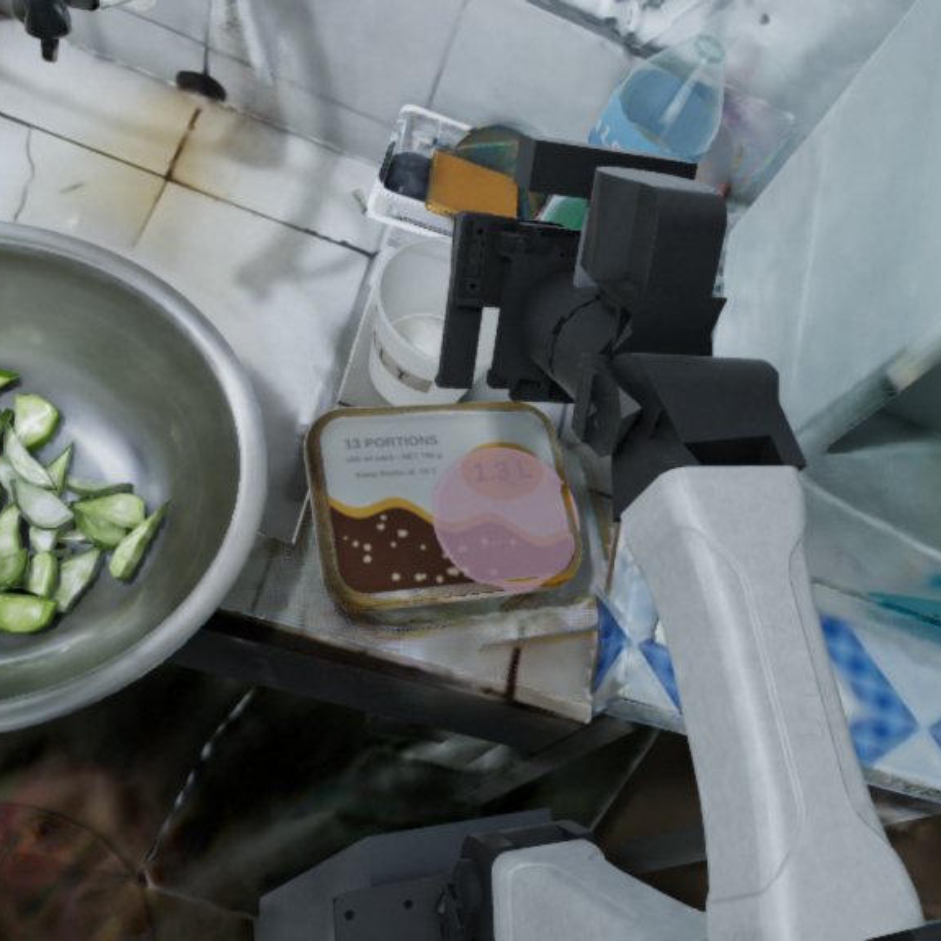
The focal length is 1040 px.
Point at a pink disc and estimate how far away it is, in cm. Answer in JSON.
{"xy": [482, 515], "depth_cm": 79.8}
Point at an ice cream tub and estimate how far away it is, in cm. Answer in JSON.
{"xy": [383, 482], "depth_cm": 78.0}
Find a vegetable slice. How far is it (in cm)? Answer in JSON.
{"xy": [36, 512], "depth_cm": 71.6}
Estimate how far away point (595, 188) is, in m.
0.481
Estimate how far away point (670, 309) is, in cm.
46.7
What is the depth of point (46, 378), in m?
0.761
